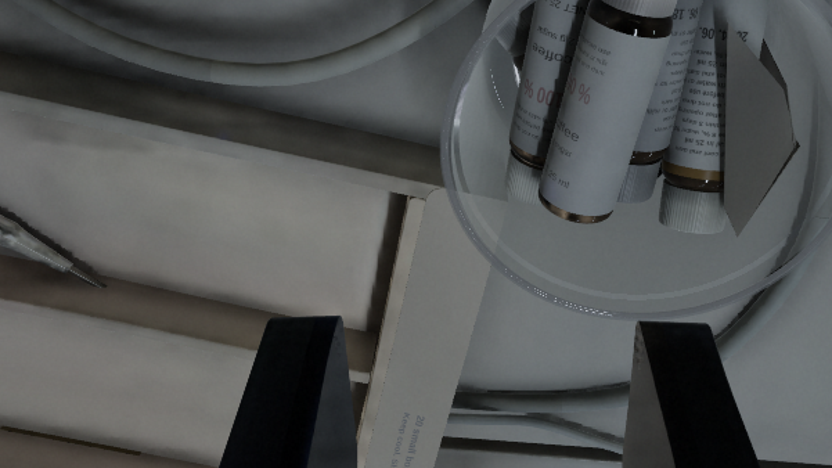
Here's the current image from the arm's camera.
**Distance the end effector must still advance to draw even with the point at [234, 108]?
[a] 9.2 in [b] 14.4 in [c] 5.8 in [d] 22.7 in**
a

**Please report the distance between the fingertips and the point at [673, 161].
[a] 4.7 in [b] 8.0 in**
b

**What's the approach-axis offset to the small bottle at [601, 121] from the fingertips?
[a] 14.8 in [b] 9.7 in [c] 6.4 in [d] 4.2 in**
c

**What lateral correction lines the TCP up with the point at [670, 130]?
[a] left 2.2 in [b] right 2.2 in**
b

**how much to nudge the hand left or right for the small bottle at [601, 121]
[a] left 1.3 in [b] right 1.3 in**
b

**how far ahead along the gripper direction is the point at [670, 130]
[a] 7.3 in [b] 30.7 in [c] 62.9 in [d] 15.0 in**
a

